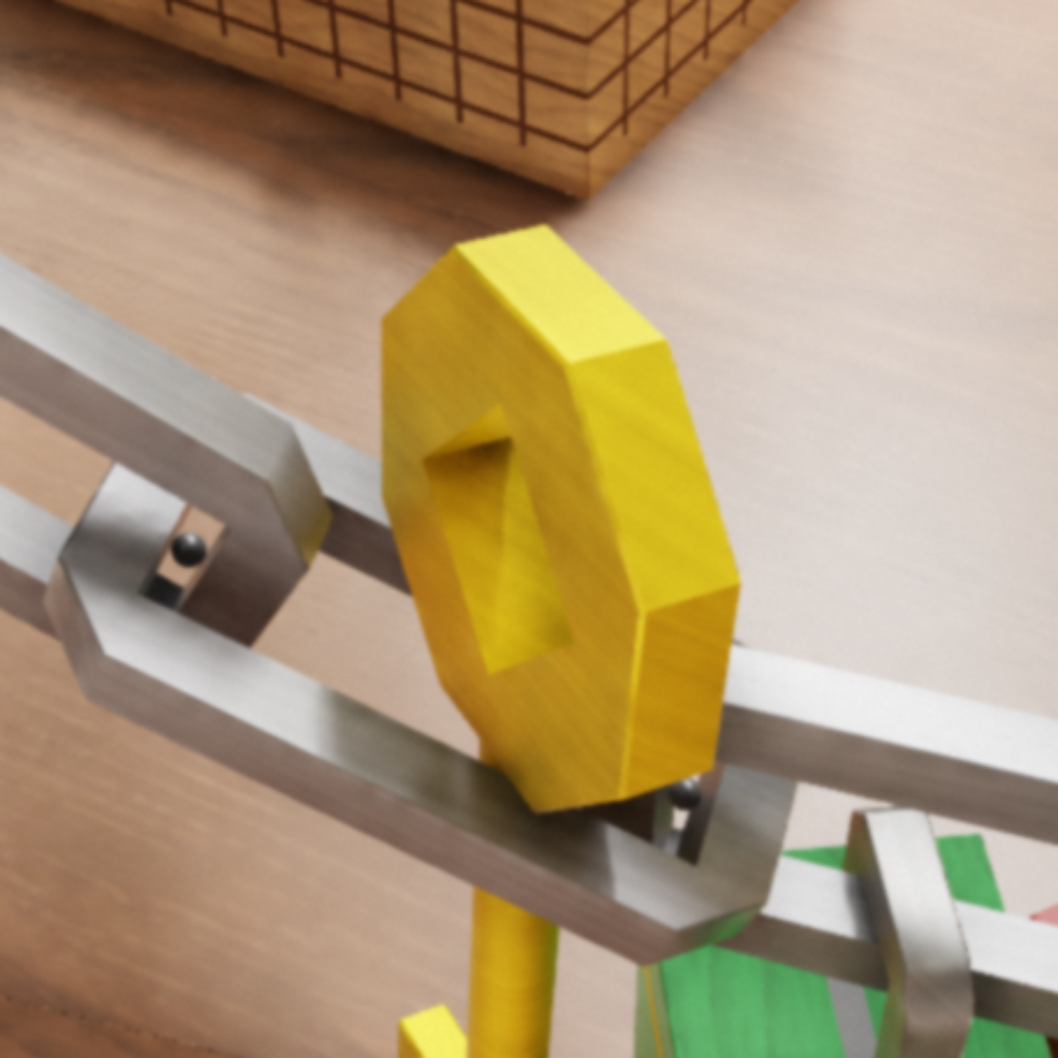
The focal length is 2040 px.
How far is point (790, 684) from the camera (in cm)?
14.1
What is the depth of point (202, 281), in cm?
41.4
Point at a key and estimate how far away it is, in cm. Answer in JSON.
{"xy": [552, 635], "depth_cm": 14.4}
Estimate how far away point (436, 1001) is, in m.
0.30
